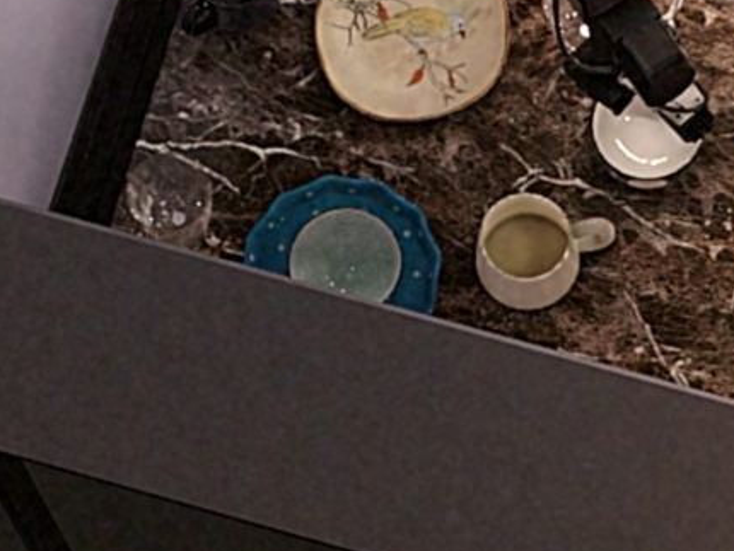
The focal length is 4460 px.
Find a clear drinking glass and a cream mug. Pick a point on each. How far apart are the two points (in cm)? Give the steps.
Clear drinking glass: at (181, 200), depth ≈ 446.2 cm
Cream mug: at (526, 265), depth ≈ 441.5 cm
Offset across the image ≈ 34.9 cm
Depth offset = 446.2 - 441.5 = 4.7 cm
Distance = √(offset across the image² + depth offset²) = √(34.9² + 4.7²) = 35.2 cm
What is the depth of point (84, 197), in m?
4.517
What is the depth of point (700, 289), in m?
4.404
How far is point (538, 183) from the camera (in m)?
4.448
